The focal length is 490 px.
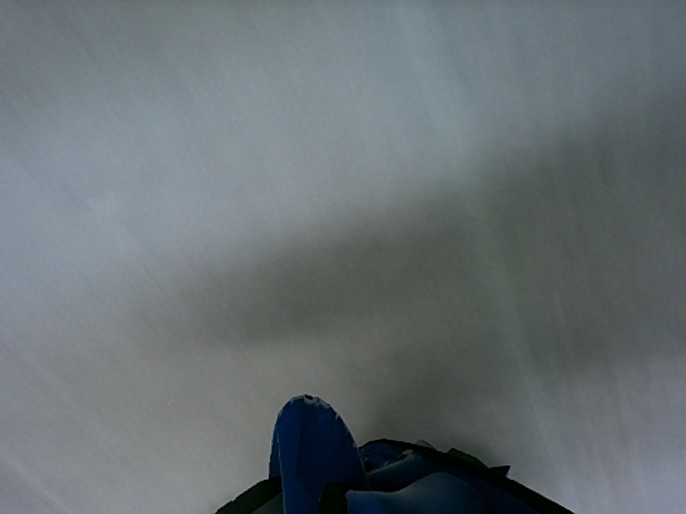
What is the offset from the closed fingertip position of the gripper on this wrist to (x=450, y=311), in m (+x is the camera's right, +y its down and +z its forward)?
(0.022, -0.025, 0.011)

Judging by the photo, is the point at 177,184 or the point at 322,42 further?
the point at 177,184

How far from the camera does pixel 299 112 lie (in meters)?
0.109

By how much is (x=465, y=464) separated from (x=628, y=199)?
0.072 meters

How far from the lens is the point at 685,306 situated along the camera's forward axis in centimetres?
12.3

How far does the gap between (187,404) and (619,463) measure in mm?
143

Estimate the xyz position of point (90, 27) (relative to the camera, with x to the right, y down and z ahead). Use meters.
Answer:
(-0.052, -0.048, 0.105)

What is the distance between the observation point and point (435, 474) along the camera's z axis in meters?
0.090

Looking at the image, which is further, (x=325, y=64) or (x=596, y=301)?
(x=596, y=301)

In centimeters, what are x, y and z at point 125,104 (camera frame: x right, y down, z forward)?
(-4.8, -3.4, 11.2)

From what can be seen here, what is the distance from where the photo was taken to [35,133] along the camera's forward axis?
118 mm

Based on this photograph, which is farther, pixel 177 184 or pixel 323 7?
pixel 177 184

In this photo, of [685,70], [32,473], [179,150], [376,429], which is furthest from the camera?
[32,473]

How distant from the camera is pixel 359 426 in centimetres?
15.9

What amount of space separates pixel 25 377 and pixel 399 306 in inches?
4.82

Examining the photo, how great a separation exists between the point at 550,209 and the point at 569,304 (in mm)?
30

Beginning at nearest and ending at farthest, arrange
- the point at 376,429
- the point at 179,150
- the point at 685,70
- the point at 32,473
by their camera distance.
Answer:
the point at 685,70
the point at 179,150
the point at 376,429
the point at 32,473

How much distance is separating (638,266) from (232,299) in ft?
0.352

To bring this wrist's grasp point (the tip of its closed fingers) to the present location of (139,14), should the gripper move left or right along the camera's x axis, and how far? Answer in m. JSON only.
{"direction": "left", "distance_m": 0.049}

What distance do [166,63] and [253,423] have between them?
0.367 feet

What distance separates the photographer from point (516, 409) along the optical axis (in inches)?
5.82

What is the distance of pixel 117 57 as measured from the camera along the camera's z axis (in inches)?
4.22

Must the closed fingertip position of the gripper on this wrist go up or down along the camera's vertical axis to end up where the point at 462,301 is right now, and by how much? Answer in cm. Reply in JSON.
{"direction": "up", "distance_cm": 2.8}

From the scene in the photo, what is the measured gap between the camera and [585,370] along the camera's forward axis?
13.7 cm

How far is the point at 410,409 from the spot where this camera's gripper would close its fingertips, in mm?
35

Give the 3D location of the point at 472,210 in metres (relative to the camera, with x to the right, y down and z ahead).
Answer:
(0.031, -0.011, 0.116)

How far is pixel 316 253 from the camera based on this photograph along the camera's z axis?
0.416ft
